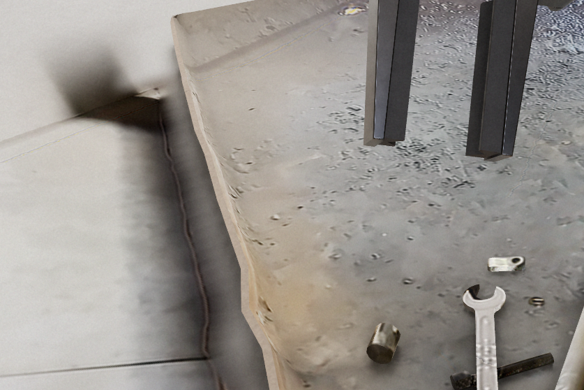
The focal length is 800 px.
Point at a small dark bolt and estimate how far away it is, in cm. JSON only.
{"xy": [502, 373], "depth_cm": 39.0}
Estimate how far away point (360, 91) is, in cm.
67.5
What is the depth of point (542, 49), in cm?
67.7
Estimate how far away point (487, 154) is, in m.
0.303
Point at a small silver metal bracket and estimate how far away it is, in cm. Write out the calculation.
Pixel: (498, 261)
Endpoints: (487, 265), (525, 262)
Size in pixels = sqrt((525 - 487)^2 + (265 - 262)^2) = 38 px
Actual size: about 2.1 cm
Distance = focal length * actual size / size in pixels = 800 * 2.1 / 38 = 44.2 cm
